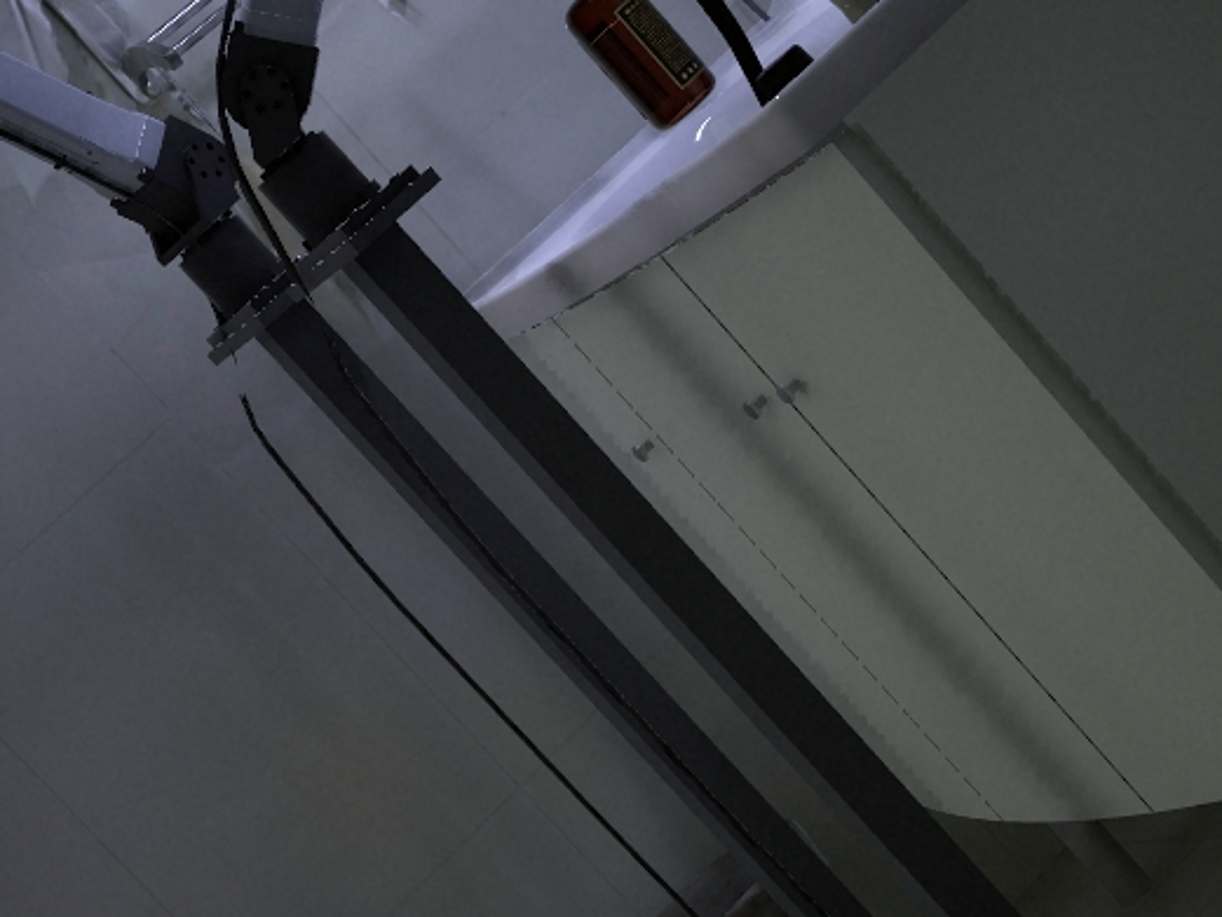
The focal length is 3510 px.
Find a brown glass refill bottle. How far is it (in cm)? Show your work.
Position in the image: (618, 36)
Endpoints: (609, 77), (669, 23)
Size in pixels = sqrt((669 - 609)^2 + (77 - 23)^2) = 81 px
Actual size ≈ 6.9 cm
Distance = focal length * actual size / size in pixels = 3510 * 6.9 / 81 = 299.0 cm
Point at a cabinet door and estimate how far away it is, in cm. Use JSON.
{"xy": [1049, 575], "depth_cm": 241.6}
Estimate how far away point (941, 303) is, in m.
2.267
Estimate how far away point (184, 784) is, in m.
3.092
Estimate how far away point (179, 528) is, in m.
3.110
